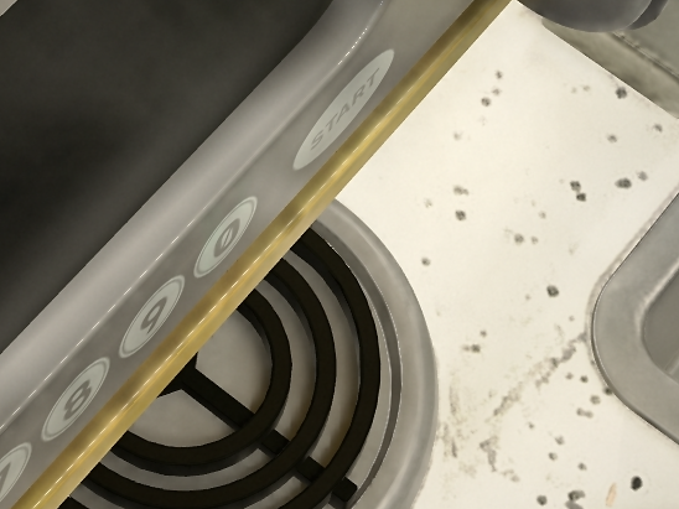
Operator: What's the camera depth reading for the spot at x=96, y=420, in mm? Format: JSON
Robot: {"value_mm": 334}
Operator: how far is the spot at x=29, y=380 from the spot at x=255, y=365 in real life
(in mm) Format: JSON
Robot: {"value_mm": 300}
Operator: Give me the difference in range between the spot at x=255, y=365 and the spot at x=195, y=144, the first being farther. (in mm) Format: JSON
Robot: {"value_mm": 284}
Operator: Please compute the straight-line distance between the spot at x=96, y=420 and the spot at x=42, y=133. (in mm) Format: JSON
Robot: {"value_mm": 80}
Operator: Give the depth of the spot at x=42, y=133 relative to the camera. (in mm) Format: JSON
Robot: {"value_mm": 265}
